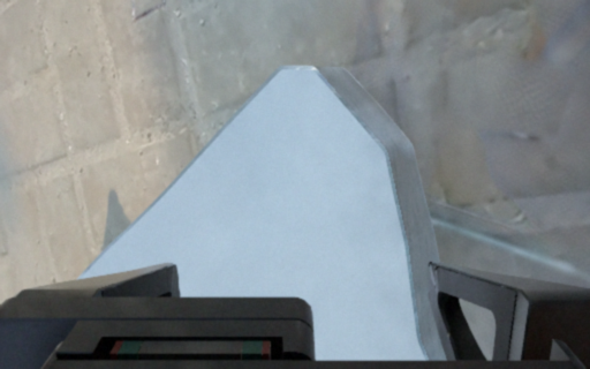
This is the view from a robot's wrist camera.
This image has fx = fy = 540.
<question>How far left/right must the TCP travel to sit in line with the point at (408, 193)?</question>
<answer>Right: 0.06 m.</answer>
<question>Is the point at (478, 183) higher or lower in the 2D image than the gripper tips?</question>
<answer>Higher.</answer>
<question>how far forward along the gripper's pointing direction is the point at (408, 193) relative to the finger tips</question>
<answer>0.09 m.</answer>
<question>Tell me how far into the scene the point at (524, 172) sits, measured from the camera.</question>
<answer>0.32 m.</answer>
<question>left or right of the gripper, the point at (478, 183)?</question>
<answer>Right.</answer>
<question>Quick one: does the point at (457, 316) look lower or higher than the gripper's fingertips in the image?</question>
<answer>Lower.</answer>
